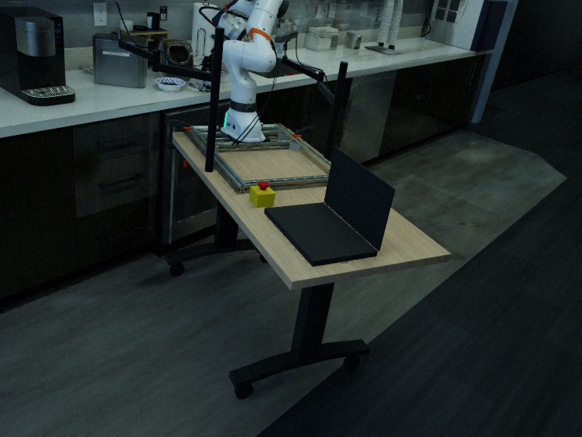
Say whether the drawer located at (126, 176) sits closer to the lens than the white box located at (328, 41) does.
yes
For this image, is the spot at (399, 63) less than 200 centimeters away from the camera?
no
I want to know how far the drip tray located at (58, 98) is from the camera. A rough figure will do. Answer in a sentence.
From where the picture was taken, the drip tray located at (58, 98) is about 231 centimeters away.
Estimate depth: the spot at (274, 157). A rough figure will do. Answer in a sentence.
The estimated depth of the spot at (274, 157) from the camera is 240 centimeters.
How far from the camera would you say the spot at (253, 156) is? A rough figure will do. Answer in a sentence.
The estimated depth of the spot at (253, 156) from the camera is 237 centimeters.
